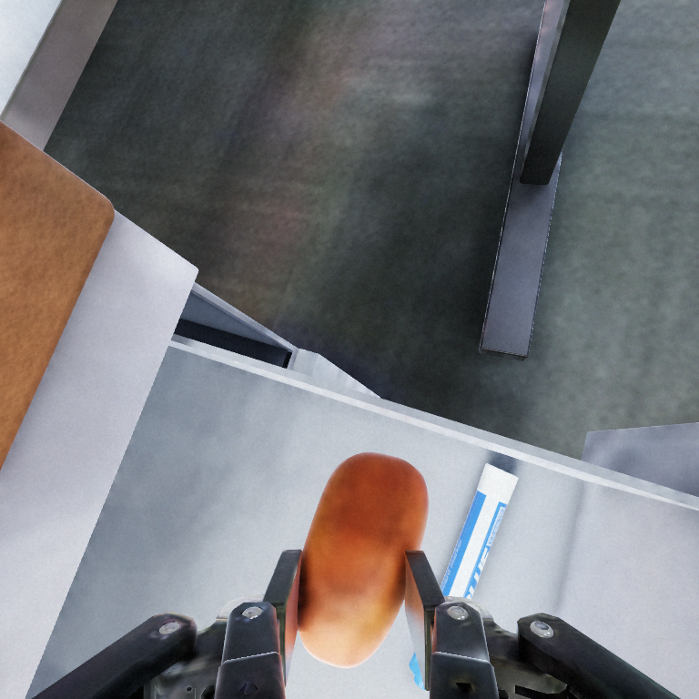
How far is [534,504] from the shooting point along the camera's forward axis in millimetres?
221

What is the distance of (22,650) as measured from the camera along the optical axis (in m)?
0.120

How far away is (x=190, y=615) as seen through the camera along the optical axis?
0.252 metres

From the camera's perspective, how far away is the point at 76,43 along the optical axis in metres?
0.937

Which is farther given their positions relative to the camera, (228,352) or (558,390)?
(558,390)

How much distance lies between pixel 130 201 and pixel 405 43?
641 millimetres

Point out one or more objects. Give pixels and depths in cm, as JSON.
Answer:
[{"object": "orange-brown rounded block", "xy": [355, 512], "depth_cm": 15.2}]

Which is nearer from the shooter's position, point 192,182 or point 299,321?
point 299,321

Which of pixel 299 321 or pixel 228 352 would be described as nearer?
pixel 228 352

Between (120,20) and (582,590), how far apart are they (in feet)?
4.633

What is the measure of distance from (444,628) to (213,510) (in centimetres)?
21.4

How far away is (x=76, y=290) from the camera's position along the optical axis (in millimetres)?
99

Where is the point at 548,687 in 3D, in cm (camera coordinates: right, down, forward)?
(4.3, 7.4, 8.4)

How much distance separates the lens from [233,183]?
768 mm

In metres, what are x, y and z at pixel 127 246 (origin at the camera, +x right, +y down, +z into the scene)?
(-0.068, -0.031, 0.118)

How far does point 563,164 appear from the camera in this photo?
616 millimetres

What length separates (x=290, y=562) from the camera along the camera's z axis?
0.422 feet

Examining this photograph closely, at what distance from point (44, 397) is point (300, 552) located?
0.094 m
